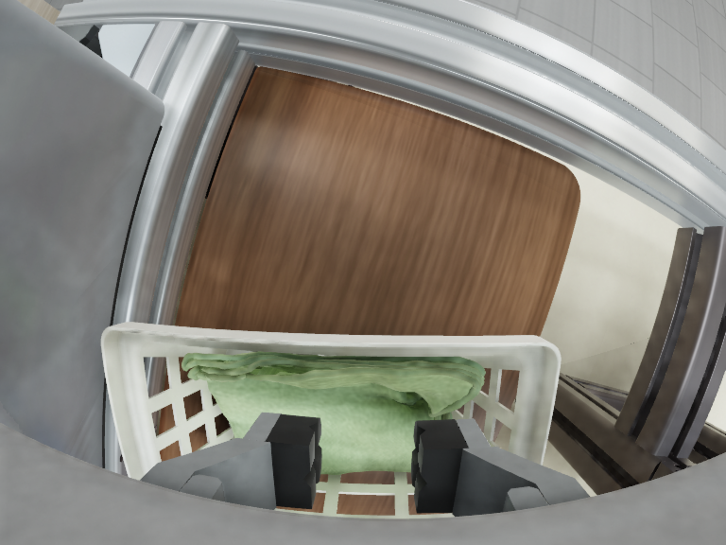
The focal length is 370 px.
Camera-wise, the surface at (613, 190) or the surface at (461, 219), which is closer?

The surface at (461, 219) is nearer.

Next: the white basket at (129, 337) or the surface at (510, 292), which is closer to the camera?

The white basket at (129, 337) is nearer the lens.

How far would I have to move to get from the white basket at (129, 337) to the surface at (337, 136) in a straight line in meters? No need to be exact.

I'd say 0.12 m.

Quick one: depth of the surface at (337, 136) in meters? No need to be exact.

It's about 0.16 m away.

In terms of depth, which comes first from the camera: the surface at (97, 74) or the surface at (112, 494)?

The surface at (112, 494) is the nearer one.

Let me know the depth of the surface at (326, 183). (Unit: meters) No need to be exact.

Around 0.16 m.

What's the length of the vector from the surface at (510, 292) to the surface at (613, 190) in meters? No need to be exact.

Approximately 0.22 m.

